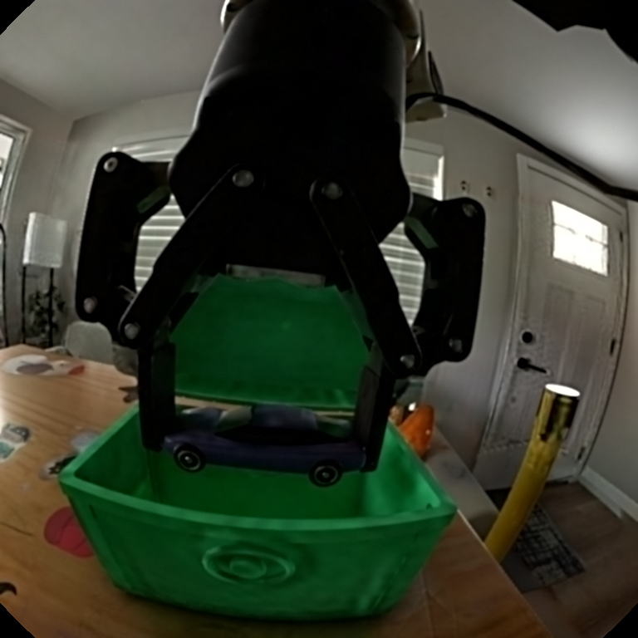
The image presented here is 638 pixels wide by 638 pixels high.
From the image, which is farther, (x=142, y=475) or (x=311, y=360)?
(x=311, y=360)

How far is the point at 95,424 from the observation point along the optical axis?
7.81 inches

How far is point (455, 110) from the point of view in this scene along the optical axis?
123.0 cm

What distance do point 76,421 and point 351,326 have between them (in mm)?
257

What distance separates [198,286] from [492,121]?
5.57 inches

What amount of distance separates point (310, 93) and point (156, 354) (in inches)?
3.64

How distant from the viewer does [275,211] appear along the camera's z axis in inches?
3.29

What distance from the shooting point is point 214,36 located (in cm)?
83.1

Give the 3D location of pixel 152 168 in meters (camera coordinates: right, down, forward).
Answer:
(-0.058, -0.053, 0.082)

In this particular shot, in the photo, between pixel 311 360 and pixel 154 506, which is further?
pixel 311 360

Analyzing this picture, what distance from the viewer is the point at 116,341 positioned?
8.4cm

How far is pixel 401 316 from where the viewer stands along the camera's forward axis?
3.50 inches

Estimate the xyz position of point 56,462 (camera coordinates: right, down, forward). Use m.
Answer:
(-0.188, 0.103, 0.133)

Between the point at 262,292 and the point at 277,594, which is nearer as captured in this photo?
the point at 277,594

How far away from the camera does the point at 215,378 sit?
0.150 m

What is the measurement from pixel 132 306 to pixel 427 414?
109.2 centimetres

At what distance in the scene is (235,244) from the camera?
8.3 centimetres

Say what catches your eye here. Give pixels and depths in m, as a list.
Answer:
- toy car [206,436]: 0.088 m
